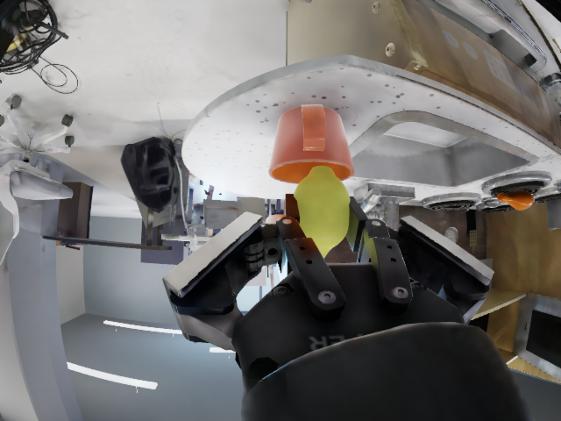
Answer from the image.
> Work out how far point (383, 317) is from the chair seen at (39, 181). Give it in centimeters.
approximately 143.2 cm
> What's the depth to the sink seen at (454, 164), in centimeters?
approximately 33.5 cm
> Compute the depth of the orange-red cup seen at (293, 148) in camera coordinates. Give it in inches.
approximately 5.7 in
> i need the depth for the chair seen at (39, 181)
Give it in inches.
approximately 32.2 in
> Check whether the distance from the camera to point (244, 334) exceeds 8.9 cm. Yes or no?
no
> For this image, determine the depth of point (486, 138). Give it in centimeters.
approximately 16.3 cm
